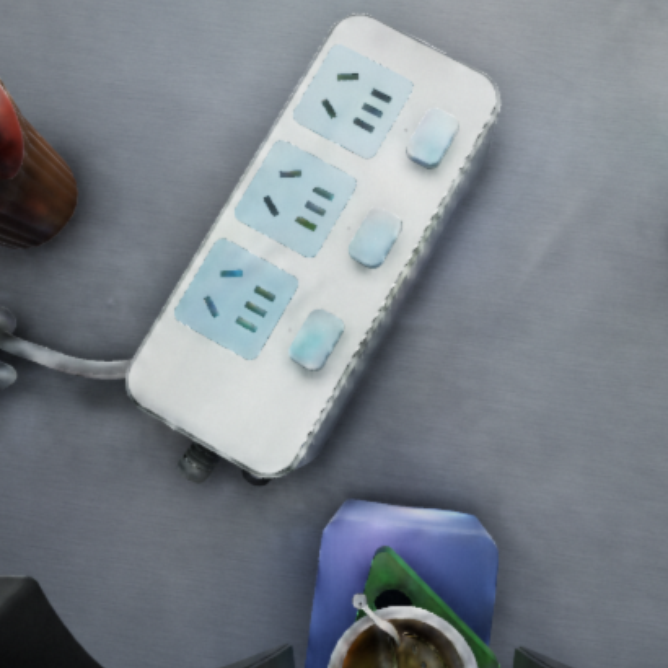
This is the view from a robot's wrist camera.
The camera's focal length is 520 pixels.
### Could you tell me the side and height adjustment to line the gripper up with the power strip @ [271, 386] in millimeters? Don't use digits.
forty-seven millimetres to the left, sixty millimetres up

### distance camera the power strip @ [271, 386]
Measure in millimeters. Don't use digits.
one hundred eighty millimetres

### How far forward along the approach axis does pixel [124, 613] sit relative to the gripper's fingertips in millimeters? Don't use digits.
forty-six millimetres

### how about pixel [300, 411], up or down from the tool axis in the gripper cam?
up

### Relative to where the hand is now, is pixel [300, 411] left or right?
left

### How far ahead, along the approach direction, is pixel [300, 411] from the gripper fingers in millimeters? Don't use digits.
fifty-four millimetres

